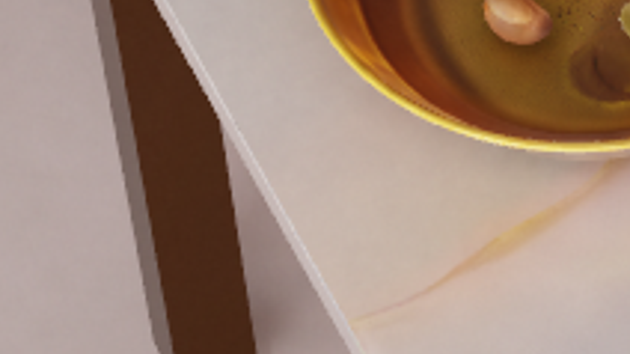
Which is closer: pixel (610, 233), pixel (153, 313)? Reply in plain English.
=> Pixel (610, 233) is closest.
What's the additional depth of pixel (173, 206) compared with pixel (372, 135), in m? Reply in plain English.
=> It's 0.65 m farther away.
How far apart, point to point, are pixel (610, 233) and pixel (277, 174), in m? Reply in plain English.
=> About 0.19 m apart.
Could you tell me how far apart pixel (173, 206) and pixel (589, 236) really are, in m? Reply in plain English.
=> Roughly 0.74 m in a straight line.
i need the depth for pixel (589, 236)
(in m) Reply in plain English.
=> Maybe 2.59 m.
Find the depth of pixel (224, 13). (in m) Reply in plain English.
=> 2.70 m, roughly.
